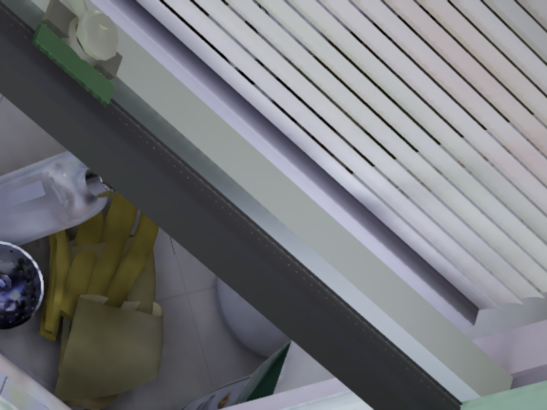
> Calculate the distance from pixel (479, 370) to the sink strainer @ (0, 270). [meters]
~0.76 m
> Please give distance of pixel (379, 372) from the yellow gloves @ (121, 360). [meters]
~0.80 m
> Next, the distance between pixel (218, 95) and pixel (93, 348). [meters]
~0.79 m
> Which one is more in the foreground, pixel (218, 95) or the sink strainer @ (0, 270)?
pixel (218, 95)
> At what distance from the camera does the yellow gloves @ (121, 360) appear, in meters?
~2.71 m
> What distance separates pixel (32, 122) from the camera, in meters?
~2.77 m
